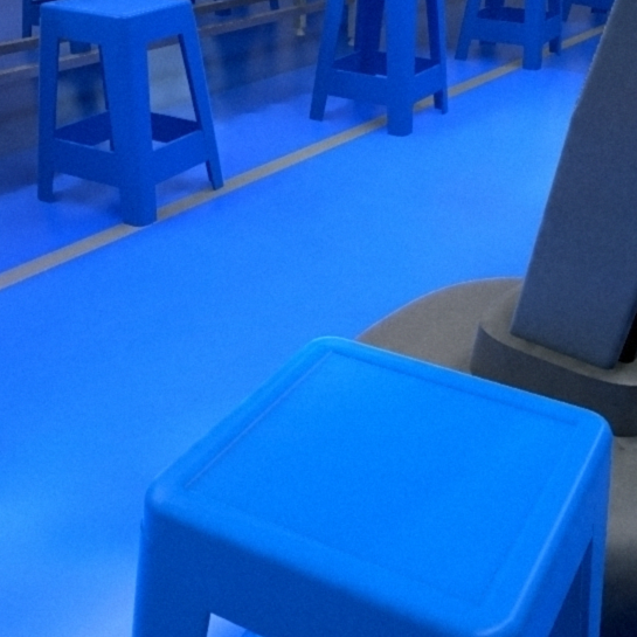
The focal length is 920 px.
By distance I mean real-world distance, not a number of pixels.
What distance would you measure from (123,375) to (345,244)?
0.676 m

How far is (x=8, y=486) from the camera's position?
1.287 m

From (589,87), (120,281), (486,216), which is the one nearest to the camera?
(589,87)

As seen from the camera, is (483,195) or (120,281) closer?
(120,281)

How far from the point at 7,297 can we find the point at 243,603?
4.467 ft

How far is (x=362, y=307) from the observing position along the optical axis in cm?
177.5

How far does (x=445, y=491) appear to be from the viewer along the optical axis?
1.954 feet

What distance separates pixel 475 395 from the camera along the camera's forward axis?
27.37 inches

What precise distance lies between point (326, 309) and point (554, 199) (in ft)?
2.936

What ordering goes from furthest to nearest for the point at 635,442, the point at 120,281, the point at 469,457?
the point at 120,281, the point at 635,442, the point at 469,457

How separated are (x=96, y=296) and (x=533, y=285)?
3.505ft

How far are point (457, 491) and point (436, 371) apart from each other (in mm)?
142

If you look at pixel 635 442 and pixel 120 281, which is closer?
pixel 635 442

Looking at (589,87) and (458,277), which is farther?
(458,277)

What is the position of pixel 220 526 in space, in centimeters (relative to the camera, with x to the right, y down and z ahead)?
(-6.0, 12.7, 55.9)

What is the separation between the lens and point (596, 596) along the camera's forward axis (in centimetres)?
71.7

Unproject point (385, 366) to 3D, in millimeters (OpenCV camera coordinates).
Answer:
(53, 38, 728)

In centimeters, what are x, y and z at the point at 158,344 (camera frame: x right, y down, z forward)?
(-28.7, 4.6, 164.0)

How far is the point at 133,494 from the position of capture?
1277 millimetres

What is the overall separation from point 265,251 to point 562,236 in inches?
44.80

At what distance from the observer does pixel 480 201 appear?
7.465ft

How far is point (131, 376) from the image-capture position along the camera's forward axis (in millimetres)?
1544

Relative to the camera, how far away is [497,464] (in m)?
0.622
